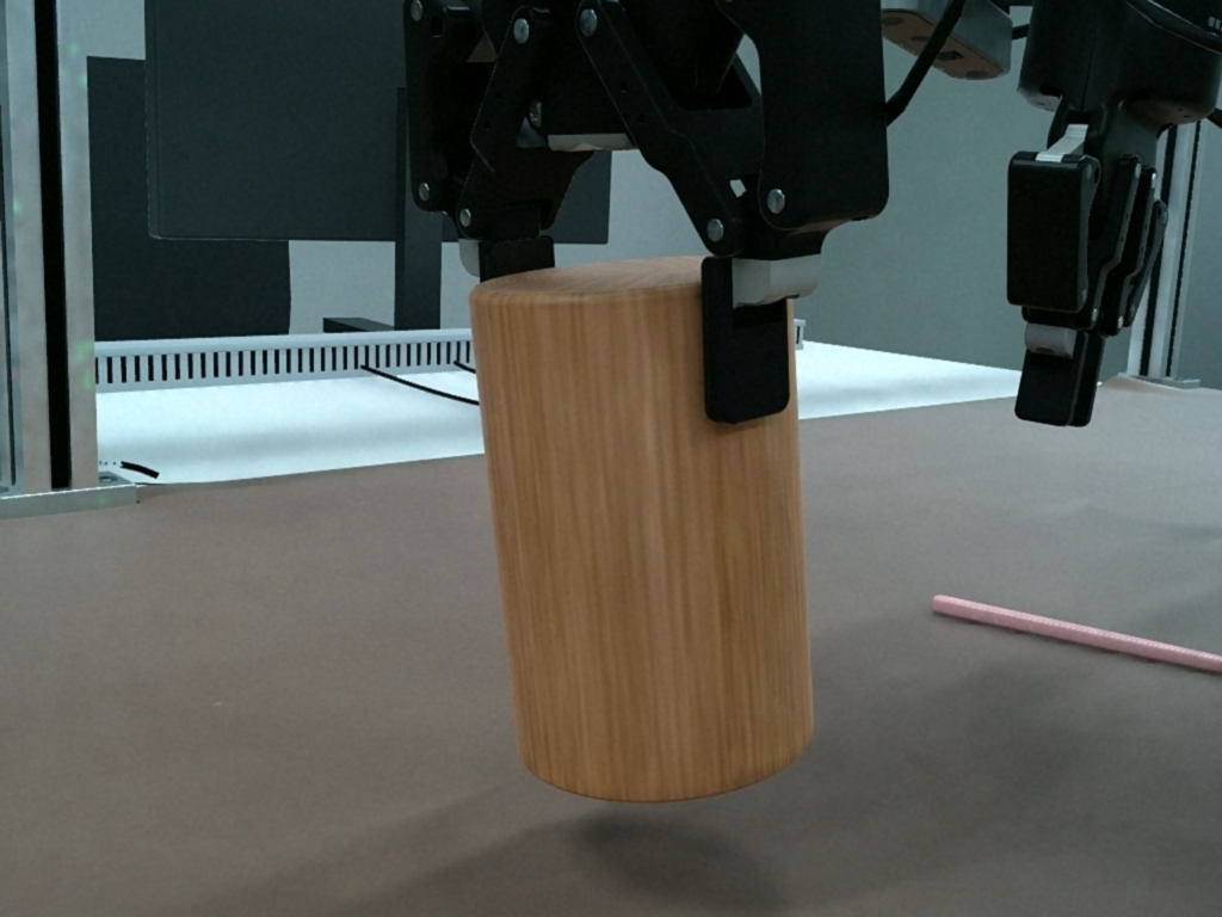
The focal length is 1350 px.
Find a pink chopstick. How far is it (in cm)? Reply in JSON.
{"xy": [1129, 645], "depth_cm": 56.6}
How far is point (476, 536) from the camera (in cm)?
71.6
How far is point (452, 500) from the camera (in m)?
0.796
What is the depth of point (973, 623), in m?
0.602
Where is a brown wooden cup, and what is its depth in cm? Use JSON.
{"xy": [642, 529], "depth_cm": 31.5}
